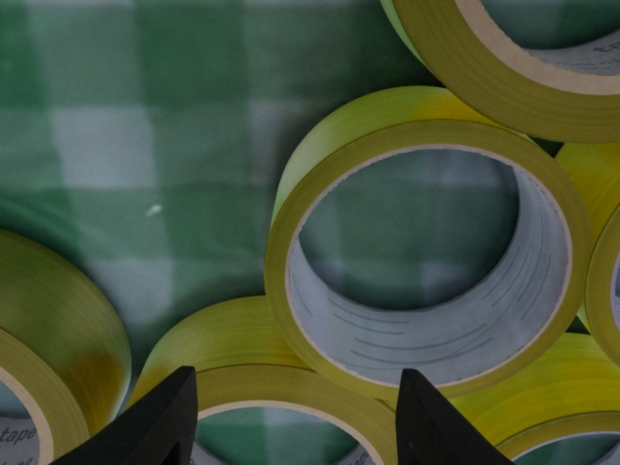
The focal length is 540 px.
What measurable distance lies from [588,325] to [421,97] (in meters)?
0.08

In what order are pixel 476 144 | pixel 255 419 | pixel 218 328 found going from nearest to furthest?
pixel 476 144, pixel 218 328, pixel 255 419

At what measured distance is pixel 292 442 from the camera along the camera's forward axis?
0.24 m

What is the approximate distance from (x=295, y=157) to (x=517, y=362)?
0.299 feet

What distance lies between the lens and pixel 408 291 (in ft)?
0.65

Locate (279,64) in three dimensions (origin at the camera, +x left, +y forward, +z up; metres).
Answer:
(0.009, 0.164, 0.051)

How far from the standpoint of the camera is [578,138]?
131mm

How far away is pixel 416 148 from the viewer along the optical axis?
133 mm

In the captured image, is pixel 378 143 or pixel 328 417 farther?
pixel 328 417

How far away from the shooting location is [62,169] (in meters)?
0.18

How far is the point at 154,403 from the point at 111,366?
0.378ft

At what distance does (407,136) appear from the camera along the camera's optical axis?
13.1cm

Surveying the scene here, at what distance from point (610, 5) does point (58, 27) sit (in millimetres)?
161

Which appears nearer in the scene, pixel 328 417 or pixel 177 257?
pixel 328 417

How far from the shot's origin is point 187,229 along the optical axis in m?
0.19

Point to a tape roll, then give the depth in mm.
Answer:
(446,353), 177 mm

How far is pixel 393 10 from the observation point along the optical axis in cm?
12.5

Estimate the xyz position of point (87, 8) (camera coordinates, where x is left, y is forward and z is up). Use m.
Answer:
(0.065, 0.158, 0.066)
